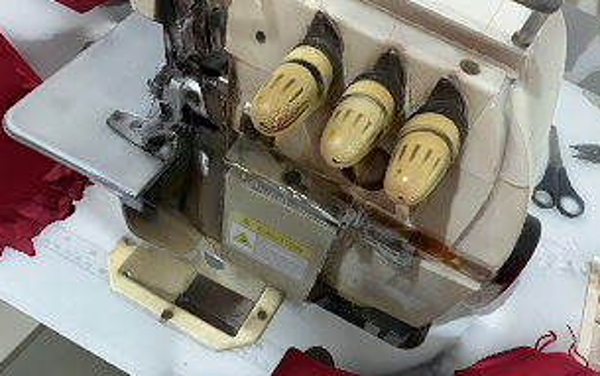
**Question:** Find the depth of the grey sewing machine plate at (73, 105). (Unit: millimeters) Number only.
**Answer:** 254

**Question:** The spot at pixel (166, 254) or the spot at pixel (382, 351): which one is nearer the camera?
**Answer:** spot at pixel (382, 351)

**Question:** I want to know how far the spot at pixel (258, 319) is from the camera. (Unit: millimeters) Number only.
**Answer:** 276

**Question:** Let me know the depth of the spot at pixel (176, 154). (Unit: millimeters) Number only.
**Answer:** 240

**Question:** Is the spot at pixel (355, 12) nearer to the camera than the spot at pixel (453, 371), or the other way round?
**Answer:** spot at pixel (355, 12)

**Question:** Please report the distance between the lens and the spot at pixel (154, 313). (Unit: millimeters) Number only.
**Answer:** 270

